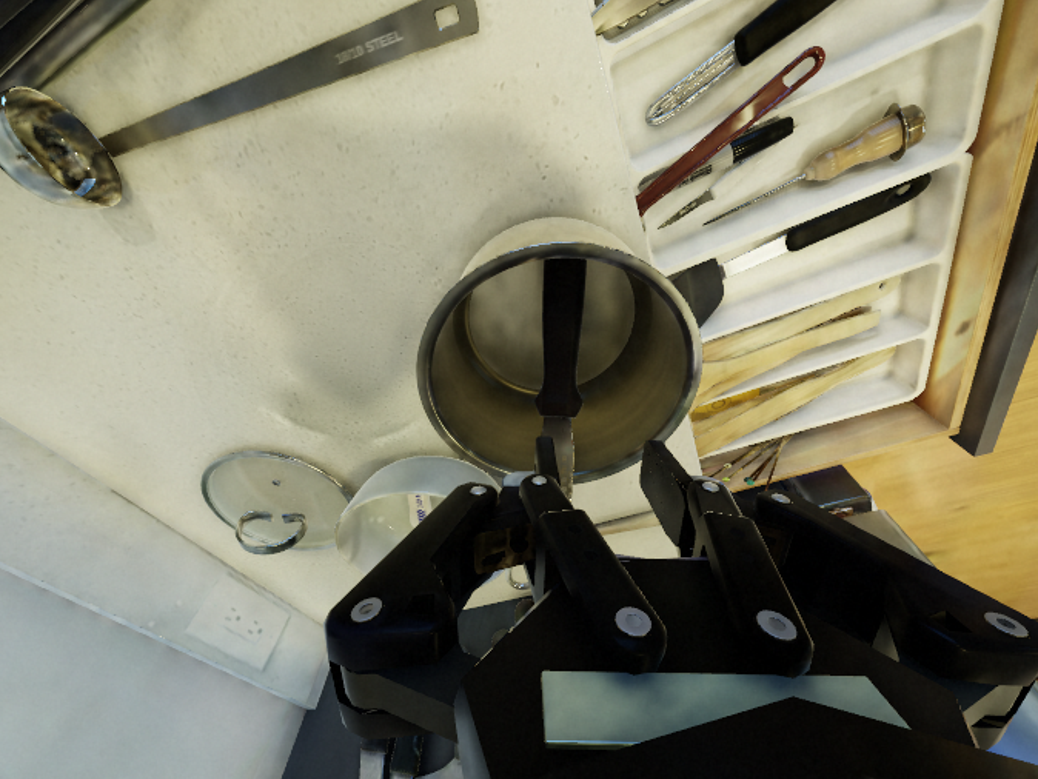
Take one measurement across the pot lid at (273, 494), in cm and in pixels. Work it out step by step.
Physical span ≈ 10.9 cm
Edge pixels: (254, 553), (287, 455)
Span in pixels = √((287 − 254)² + (553 − 455)²) = 103 px
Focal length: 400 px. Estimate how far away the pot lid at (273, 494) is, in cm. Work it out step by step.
Distance = focal length × physical span / span in pixels = 400 × 10.9 / 103 = 42.3 cm
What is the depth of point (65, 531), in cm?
41.8
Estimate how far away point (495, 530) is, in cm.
11.5
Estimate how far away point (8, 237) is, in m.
0.30
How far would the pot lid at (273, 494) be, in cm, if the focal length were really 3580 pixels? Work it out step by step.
Distance = focal length × physical span / span in pixels = 3580 × 10.9 / 103 = 378.9 cm
